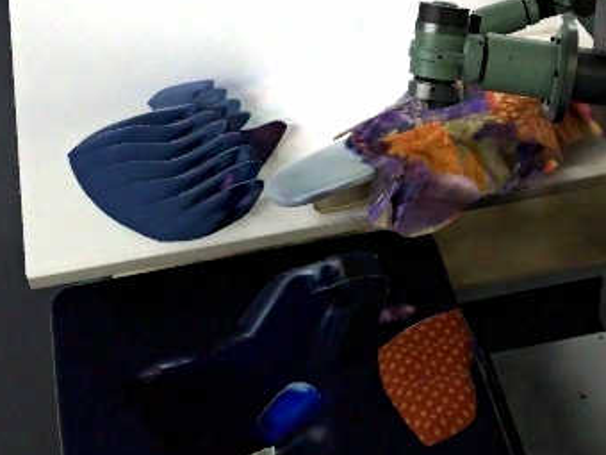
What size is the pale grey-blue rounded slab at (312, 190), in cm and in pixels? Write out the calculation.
Actual span ≈ 19.5 cm
Edge pixels: (280, 206), (367, 165)
Span in pixels = √((367 - 280)² + (206 - 165)²) = 96 px
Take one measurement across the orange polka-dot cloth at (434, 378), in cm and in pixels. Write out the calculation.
Actual span ≈ 19.4 cm
Edge pixels: (390, 401), (472, 360)
Span in pixels = √((472 - 390)² + (401 - 360)²) = 92 px
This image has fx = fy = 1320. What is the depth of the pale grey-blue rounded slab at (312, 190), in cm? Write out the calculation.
Distance = focal length · actual span / span in pixels = 1320 · 19.5 / 96 = 268.1 cm
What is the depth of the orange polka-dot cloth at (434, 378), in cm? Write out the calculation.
Distance = focal length · actual span / span in pixels = 1320 · 19.4 / 92 = 278.3 cm
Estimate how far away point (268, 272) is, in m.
2.906
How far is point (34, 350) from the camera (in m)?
3.604
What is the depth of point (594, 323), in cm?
360.1
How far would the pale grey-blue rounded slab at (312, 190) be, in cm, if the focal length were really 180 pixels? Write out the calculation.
Distance = focal length · actual span / span in pixels = 180 · 19.5 / 96 = 36.6 cm
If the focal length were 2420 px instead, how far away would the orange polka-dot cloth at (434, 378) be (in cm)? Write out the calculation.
Distance = focal length · actual span / span in pixels = 2420 · 19.4 / 92 = 510.3 cm
